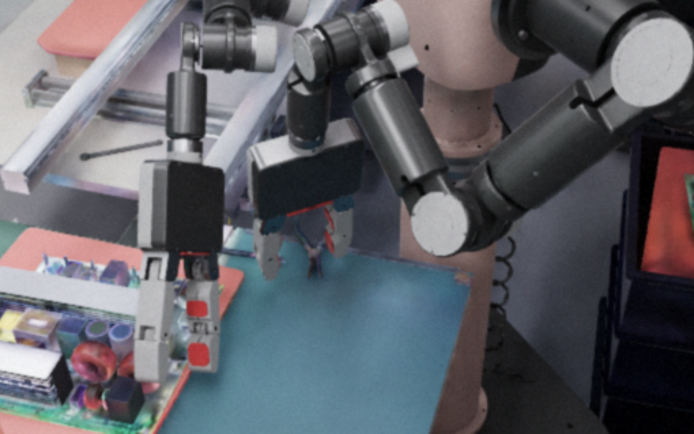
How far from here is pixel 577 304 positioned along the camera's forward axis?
2.44 m

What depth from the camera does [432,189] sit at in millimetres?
1079

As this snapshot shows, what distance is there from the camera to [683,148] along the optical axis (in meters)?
1.95

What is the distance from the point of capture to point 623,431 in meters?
1.93

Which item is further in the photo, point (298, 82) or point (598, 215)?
point (598, 215)

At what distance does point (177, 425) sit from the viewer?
1306 millimetres

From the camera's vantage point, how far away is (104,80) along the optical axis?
191.0 centimetres

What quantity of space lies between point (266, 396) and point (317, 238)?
1311mm

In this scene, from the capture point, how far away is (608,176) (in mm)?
2826

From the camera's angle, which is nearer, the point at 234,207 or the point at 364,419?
the point at 364,419

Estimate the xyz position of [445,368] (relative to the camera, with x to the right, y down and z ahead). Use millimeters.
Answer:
(135, 207, 1376)

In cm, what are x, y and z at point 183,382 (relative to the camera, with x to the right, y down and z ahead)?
(-22.2, 22.4, 134.9)

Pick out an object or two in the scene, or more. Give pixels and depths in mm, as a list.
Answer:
- metal rail [31, 151]: 1739 mm

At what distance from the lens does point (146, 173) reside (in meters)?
1.21

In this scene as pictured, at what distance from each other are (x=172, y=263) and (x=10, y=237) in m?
0.51

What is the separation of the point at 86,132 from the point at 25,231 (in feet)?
1.31

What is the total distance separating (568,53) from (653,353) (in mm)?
843

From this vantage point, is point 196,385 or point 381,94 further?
point 196,385
